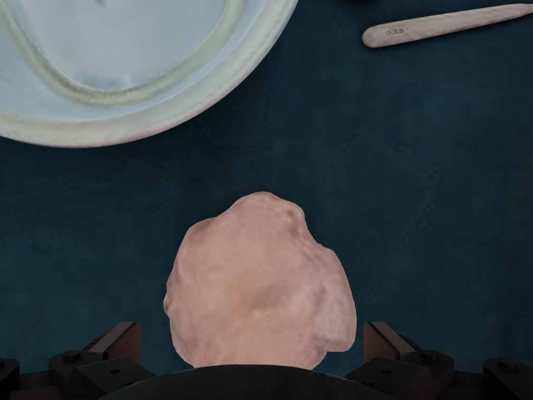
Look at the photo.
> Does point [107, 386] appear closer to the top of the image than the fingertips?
No.
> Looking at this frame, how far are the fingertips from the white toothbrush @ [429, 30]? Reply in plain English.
254 mm from the fingertips.
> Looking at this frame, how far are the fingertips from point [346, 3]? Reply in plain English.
253 mm from the fingertips.
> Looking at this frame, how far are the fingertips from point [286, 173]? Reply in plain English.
162 mm from the fingertips.
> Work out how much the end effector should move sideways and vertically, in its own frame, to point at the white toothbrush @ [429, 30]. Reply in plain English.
Shift 124 mm right and 177 mm up.
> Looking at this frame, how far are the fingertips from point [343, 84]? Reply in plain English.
210 mm from the fingertips.
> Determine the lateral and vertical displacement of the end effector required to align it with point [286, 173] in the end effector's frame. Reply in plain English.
Move 24 mm right and 77 mm up.
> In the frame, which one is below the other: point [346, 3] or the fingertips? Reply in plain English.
In the frame, the fingertips are below point [346, 3].
